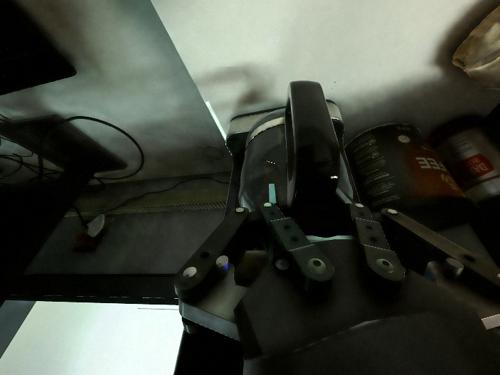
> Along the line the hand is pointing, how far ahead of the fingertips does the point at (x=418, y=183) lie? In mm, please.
83 millimeters in the pointing direction.
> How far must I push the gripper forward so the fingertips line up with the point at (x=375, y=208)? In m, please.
Still 0.085 meters.
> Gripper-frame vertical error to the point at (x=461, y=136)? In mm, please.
Go 30 millimeters up.
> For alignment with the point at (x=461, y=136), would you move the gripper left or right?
Right for the point at (x=461, y=136).
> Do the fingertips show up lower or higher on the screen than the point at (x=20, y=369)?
The fingertips are higher in the 2D image.
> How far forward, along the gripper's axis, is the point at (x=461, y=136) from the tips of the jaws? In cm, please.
Roughly 15.0 centimeters ahead of the tips.
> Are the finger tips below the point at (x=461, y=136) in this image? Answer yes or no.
Yes.
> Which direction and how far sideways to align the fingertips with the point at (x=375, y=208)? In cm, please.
Around 13.4 centimeters right.
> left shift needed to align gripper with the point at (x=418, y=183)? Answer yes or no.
No.
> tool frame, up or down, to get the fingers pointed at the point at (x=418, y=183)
Move the gripper down.
